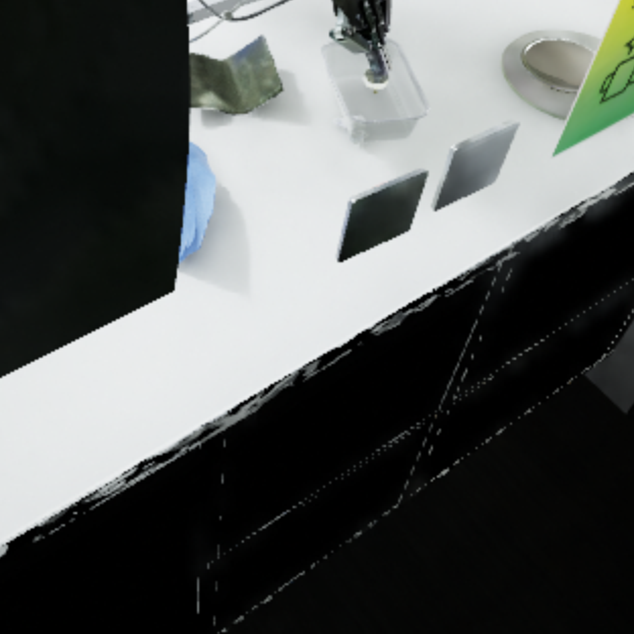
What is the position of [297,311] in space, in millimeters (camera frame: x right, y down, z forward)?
(-23, -8, 989)

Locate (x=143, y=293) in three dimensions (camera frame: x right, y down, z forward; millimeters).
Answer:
(-131, -19, 655)

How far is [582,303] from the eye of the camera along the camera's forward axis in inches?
59.48

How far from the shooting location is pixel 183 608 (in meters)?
1.30

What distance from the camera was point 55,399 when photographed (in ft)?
2.92

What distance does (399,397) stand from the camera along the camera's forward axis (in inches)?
48.64

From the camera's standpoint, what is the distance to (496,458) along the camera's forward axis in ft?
6.36

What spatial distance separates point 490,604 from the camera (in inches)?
68.87

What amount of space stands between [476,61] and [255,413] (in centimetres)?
66.7

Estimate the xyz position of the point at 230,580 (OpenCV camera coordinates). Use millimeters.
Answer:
(-132, 393, 1346)

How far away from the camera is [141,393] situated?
0.91 meters

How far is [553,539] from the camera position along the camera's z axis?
1.84m

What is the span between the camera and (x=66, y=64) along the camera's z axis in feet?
1.49
